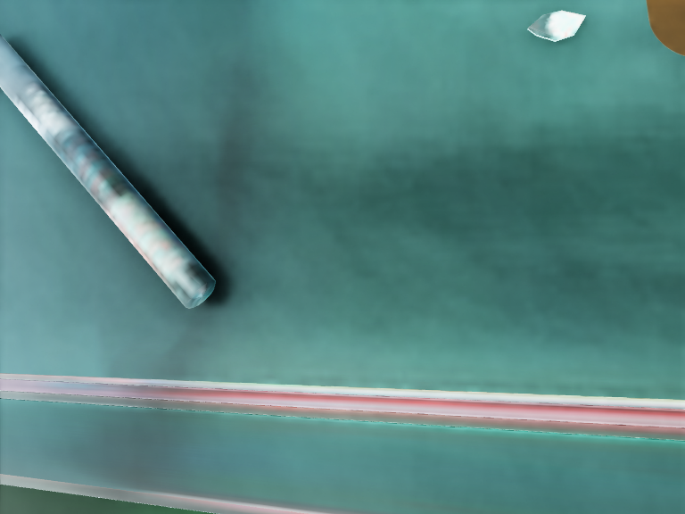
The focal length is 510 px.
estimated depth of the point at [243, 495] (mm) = 176
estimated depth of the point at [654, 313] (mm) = 133
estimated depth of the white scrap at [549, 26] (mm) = 136
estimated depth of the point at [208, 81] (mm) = 174
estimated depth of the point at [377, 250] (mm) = 157
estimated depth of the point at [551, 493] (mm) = 143
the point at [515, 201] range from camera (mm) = 143
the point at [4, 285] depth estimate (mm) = 209
